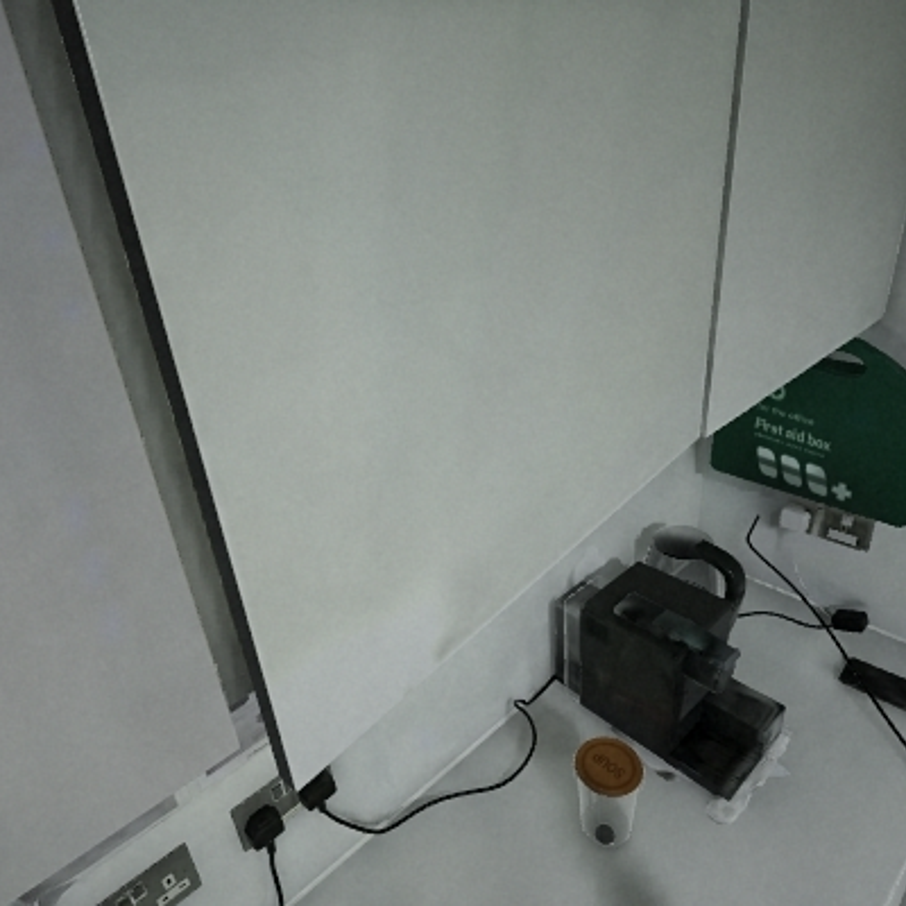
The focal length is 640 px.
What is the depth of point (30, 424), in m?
0.294
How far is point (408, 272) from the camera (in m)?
0.353
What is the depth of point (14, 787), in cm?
33.6
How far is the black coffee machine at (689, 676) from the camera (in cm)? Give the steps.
Physical size ≈ 38.6 cm
Edges: (582, 604), (778, 736)
Apparent size = sqrt((778 - 582)^2 + (736 - 604)^2) = 236 px
Distance from the camera = focal length * physical size / apparent size = 640 * 38.6 / 236 = 104.7 cm
